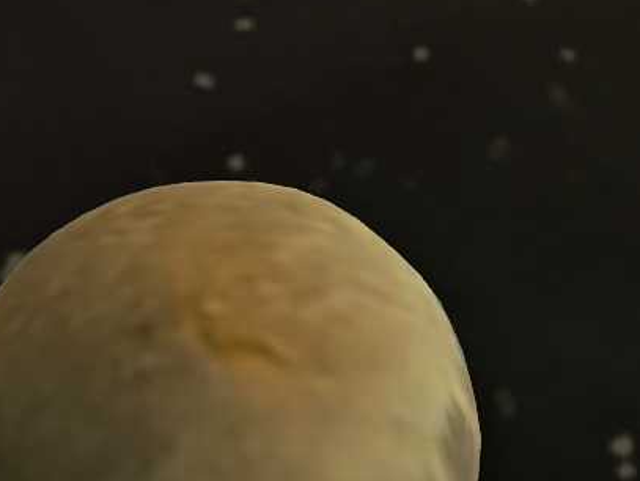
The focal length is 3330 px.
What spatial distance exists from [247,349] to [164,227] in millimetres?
26

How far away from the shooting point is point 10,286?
49.0cm

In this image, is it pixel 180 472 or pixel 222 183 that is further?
pixel 222 183

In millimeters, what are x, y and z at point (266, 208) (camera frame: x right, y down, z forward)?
(-8, -5, 488)

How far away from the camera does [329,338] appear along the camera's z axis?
0.471 meters

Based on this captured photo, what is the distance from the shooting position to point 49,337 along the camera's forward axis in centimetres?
47.5

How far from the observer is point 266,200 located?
0.491m

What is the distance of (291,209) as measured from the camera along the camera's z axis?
49.0cm

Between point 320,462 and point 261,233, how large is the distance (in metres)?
0.038

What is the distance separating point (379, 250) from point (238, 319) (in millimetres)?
31

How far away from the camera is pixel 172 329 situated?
0.468 metres

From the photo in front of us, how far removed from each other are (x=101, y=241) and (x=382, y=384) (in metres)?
0.047

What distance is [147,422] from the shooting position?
46.3cm

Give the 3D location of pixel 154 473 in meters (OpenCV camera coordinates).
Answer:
(-0.023, 0.032, 0.461)

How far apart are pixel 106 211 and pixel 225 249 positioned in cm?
2.4

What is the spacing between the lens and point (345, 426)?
46.6 centimetres

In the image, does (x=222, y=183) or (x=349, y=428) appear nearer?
(x=349, y=428)

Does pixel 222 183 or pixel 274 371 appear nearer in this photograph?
pixel 274 371

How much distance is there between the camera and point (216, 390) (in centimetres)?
46.4

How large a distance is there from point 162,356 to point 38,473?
2.5cm

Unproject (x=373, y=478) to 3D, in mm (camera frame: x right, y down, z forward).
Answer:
(8, 33, 467)
